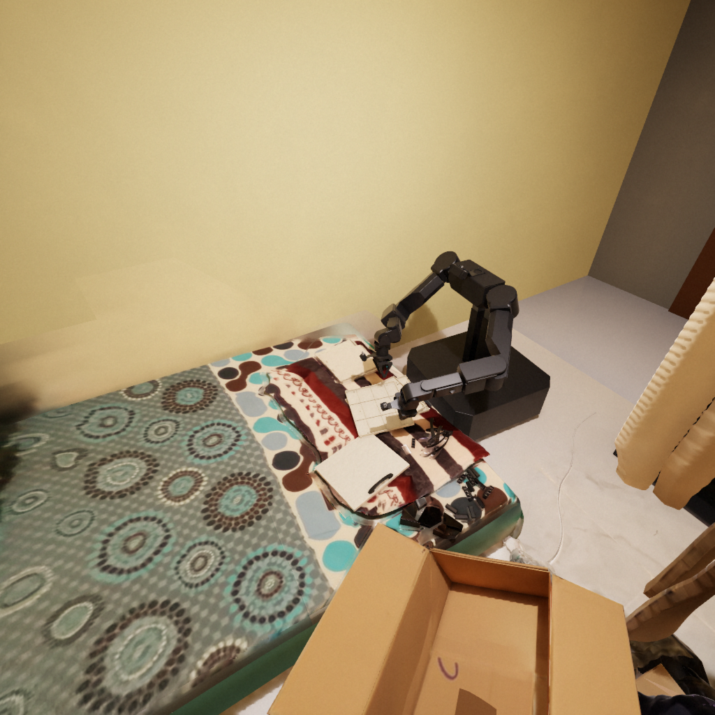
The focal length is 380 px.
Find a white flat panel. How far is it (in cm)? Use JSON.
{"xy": [352, 479], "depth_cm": 141.0}
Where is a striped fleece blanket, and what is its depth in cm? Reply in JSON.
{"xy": [329, 429], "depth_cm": 162.0}
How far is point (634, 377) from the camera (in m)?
2.35
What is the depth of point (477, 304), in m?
1.68
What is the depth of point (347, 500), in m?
1.34
